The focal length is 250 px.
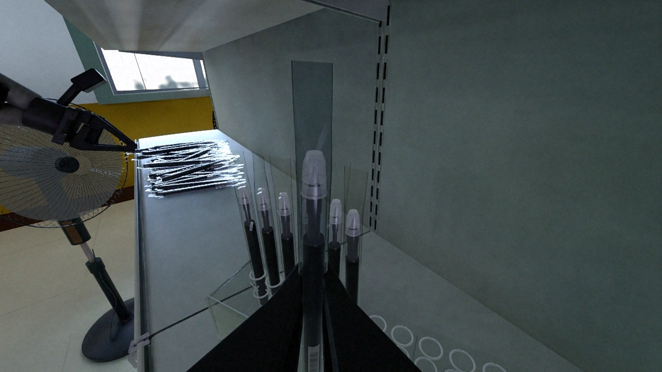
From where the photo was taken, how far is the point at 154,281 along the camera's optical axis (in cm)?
27.4

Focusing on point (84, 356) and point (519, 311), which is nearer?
point (519, 311)

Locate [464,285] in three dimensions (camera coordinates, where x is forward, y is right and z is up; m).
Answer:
(0.256, 0.139, -0.104)

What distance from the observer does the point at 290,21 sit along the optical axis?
1.260 feet

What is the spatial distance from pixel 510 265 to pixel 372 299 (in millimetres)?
127

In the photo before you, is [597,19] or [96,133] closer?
[597,19]

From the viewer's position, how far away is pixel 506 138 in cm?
18.9

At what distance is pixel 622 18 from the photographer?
13.1cm

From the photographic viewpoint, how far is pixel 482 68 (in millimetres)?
190

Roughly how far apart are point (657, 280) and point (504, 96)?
0.470 feet

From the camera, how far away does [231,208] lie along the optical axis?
0.42m

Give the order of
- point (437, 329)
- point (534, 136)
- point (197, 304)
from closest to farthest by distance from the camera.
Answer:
point (534, 136), point (437, 329), point (197, 304)

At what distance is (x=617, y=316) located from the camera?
16.5 cm

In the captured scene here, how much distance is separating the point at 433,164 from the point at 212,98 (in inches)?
38.06

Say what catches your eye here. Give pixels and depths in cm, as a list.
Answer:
- pedestal fan (40, 170): 82.6 cm
- black pen (284, 188): 15.7 cm

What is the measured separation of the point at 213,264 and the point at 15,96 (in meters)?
0.44

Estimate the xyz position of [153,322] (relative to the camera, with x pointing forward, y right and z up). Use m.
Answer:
(0.229, -0.165, -0.127)

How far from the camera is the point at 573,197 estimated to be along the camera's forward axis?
6.55 inches
